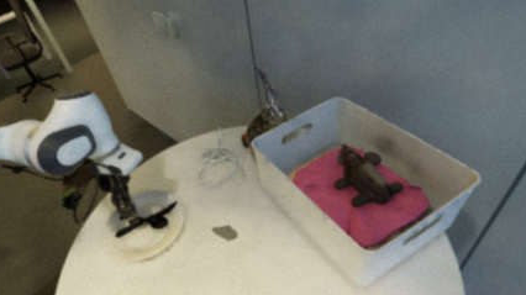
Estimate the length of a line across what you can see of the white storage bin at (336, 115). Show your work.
Physical span ≈ 40.4 cm
Opposite edges: (305, 111), (427, 241)
Span in the image = √((427 − 305)² + (241 − 111)²) = 178 px
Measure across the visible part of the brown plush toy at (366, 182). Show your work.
Physical span ≈ 14.4 cm
Opposite edges: (340, 150), (383, 203)
Span in the image = √((383 − 340)² + (203 − 150)²) = 68 px
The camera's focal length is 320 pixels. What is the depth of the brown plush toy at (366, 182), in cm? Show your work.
Distance = focal length × physical span / span in the image = 320 × 14.4 / 68 = 67.8 cm
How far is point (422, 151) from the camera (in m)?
0.69
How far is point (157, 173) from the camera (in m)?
1.02
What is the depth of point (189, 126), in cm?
244.9
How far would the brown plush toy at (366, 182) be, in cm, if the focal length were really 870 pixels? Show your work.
Distance = focal length × physical span / span in the image = 870 × 14.4 / 68 = 184.2 cm
